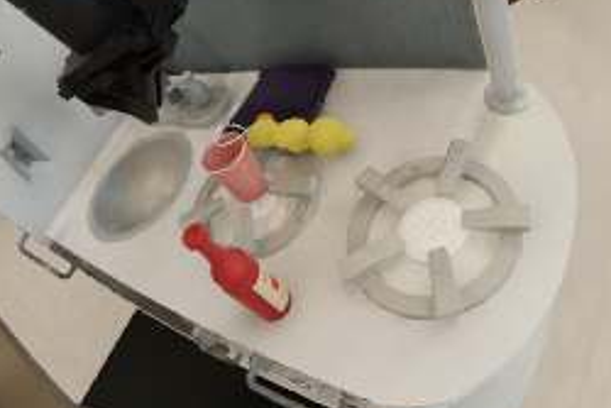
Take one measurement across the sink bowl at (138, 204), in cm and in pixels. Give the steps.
Actual size ≈ 16.4 cm
Opposite edges: (91, 234), (188, 138)
Size in pixels = √((188 − 91)² + (234 − 138)²) = 136 px
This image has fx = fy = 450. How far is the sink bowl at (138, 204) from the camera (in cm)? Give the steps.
Depth = focal length × actual size / size in pixels = 450 × 16.4 / 136 = 54.3 cm
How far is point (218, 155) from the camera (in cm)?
39.1
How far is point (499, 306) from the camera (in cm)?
24.4
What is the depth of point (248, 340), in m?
0.323
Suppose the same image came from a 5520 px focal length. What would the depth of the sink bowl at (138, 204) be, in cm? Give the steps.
Depth = focal length × actual size / size in pixels = 5520 × 16.4 / 136 = 665.6 cm
